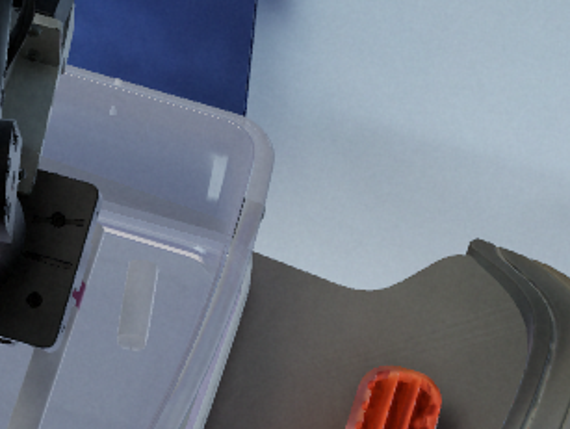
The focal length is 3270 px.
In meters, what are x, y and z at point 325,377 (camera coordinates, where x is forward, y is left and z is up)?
(1.355, -0.017, -0.068)

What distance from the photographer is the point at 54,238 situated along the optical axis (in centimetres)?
120.7

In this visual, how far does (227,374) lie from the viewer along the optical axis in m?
1.353

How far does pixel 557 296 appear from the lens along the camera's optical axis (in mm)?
1373

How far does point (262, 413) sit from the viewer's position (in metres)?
1.343

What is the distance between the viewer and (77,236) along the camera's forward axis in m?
1.206

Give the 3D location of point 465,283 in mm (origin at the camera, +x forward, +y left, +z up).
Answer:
(1386, -76, -29)

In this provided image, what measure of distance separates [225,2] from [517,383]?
20.1cm

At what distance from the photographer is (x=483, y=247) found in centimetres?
139.0

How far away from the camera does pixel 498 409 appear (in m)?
1.352

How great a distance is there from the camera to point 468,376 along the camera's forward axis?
1.360m

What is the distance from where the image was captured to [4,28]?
113.2cm

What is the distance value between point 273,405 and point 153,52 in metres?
0.177

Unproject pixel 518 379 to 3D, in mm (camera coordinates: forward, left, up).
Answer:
(1361, -97, -69)
